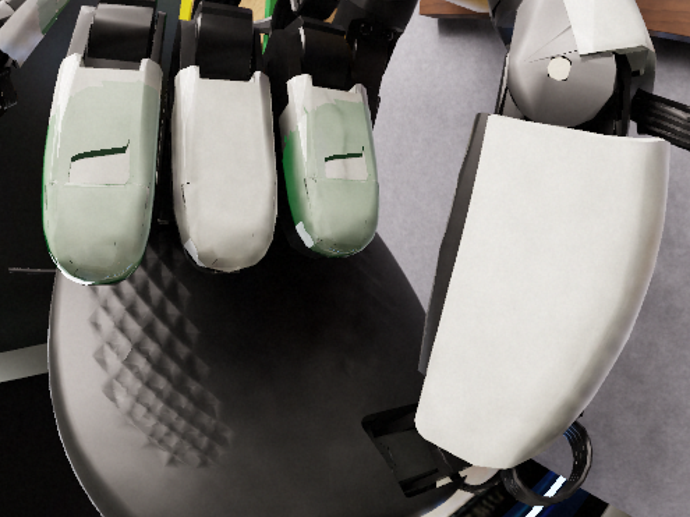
1. The spot at pixel 400,21 — depth in m?
0.097
2. What is the true 3D distance from the spot at pixel 437,159 to the spot at pixel 335,71 in m?
0.148
3. What's the depth of the spot at pixel 142,339 in this frame in m?
0.070
